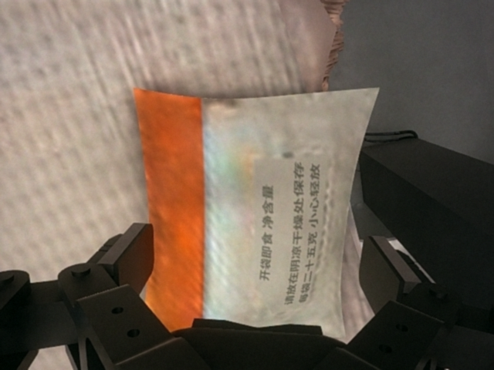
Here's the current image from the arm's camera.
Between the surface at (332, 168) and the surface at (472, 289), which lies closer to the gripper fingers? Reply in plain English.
That would be the surface at (332, 168).
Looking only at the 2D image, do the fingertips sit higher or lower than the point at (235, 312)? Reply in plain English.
The fingertips are higher in the 2D image.
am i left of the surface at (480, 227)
yes
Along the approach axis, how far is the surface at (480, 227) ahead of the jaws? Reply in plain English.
The surface at (480, 227): 239 millimetres.
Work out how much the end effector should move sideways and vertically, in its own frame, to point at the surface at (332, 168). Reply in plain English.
Aligning the claw with the surface at (332, 168) in the end effector's frame takes 31 millimetres to the right and 32 millimetres up.
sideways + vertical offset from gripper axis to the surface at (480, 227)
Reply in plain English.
Move the gripper 247 millimetres to the right and 87 millimetres down.
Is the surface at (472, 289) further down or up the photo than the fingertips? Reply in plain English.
The surface at (472, 289) is further down in the photo.
